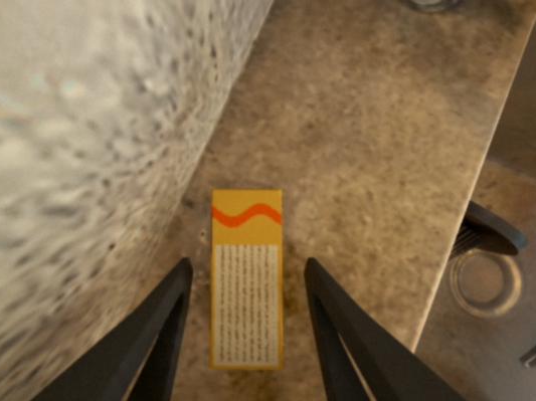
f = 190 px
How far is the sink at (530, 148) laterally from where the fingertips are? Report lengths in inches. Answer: Probably 13 in right.
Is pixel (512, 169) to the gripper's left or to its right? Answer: Right, as far as I can tell.
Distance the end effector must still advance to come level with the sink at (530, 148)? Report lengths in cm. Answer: That'd be 16 cm.
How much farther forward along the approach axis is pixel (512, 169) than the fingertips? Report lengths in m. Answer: About 0.18 m, forward only.
